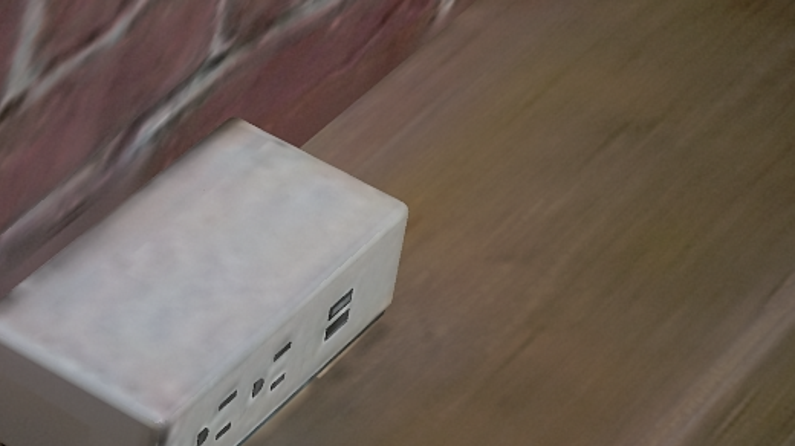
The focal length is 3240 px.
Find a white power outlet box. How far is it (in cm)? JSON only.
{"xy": [171, 359], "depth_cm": 97.2}
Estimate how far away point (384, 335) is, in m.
1.065
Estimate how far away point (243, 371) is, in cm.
98.5
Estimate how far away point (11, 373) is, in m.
0.976
